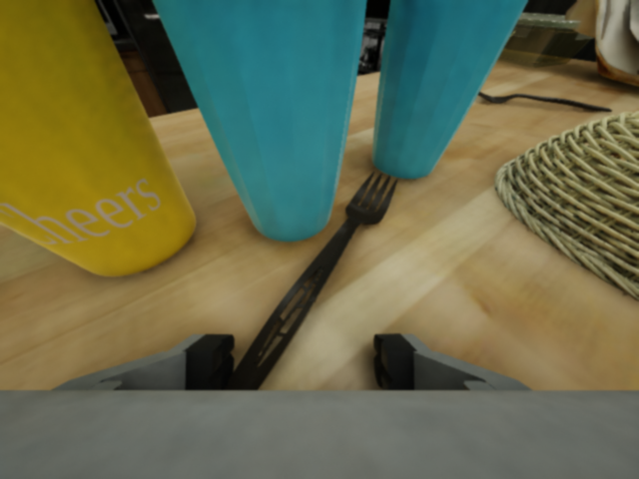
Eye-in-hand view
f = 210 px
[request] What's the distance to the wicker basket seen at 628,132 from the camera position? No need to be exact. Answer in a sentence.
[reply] The wicker basket seen at 628,132 appears at a camera distance of 12 cm.
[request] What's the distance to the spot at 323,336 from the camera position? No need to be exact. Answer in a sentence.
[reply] The spot at 323,336 appears at a camera distance of 9 cm.
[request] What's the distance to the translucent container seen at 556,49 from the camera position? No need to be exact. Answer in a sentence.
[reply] The translucent container seen at 556,49 appears at a camera distance of 39 cm.
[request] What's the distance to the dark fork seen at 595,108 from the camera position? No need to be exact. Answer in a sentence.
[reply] The dark fork seen at 595,108 appears at a camera distance of 26 cm.
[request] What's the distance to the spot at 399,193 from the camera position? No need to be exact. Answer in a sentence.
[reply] The spot at 399,193 appears at a camera distance of 16 cm.
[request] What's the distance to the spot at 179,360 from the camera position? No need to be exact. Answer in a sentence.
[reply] The spot at 179,360 appears at a camera distance of 6 cm.
